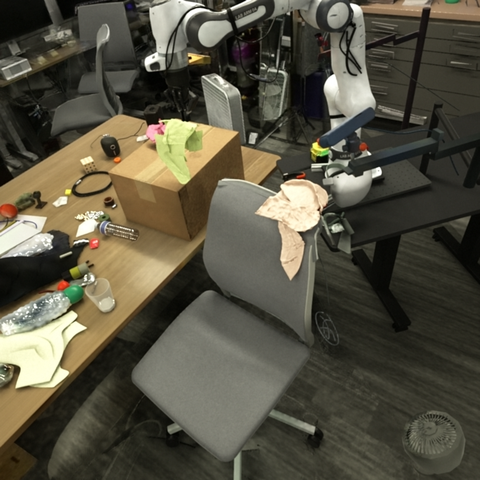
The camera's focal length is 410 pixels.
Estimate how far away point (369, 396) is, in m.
1.876
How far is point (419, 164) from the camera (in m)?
1.774
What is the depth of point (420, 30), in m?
1.854
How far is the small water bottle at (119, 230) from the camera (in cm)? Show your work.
Real size ≈ 19.5 cm
Endpoints: (97, 225), (139, 236)
Size in the image = √((139 - 97)² + (236 - 225)²) = 43 px
Depth = focal length × real size / size in the image = 410 × 19.5 / 43 = 185.9 cm
